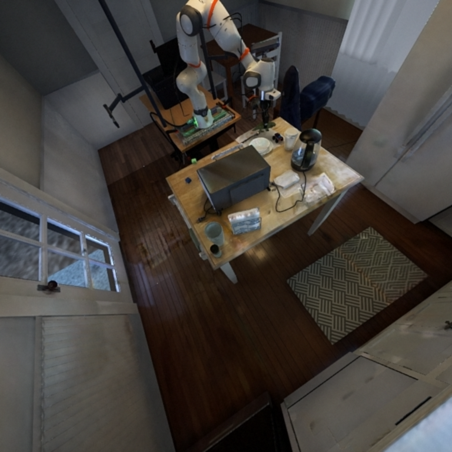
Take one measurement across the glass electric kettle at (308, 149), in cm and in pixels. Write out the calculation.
Actual size ≈ 14.5 cm
Edge pixels: (294, 145), (318, 153)
Size in the image = sqrt((318 - 294)^2 + (153 - 145)^2) = 25 px
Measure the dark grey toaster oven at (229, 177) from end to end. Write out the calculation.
Actual size ≈ 36.3 cm
Edge pixels: (204, 190), (266, 161)
Size in the image = sqrt((266 - 204)^2 + (190 - 161)^2) = 68 px
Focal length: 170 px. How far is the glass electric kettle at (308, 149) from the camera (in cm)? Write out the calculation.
Distance from the camera = focal length * actual size / size in the image = 170 * 14.5 / 25 = 98.6 cm
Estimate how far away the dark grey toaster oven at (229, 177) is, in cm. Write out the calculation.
Distance from the camera = focal length * actual size / size in the image = 170 * 36.3 / 68 = 90.7 cm
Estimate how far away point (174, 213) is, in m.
2.25
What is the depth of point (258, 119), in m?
2.81
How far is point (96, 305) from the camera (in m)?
1.33
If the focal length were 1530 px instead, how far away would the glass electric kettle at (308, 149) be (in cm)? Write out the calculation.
Distance from the camera = focal length * actual size / size in the image = 1530 * 14.5 / 25 = 887.4 cm
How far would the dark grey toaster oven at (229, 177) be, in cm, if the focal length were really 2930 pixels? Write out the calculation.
Distance from the camera = focal length * actual size / size in the image = 2930 * 36.3 / 68 = 1564.1 cm
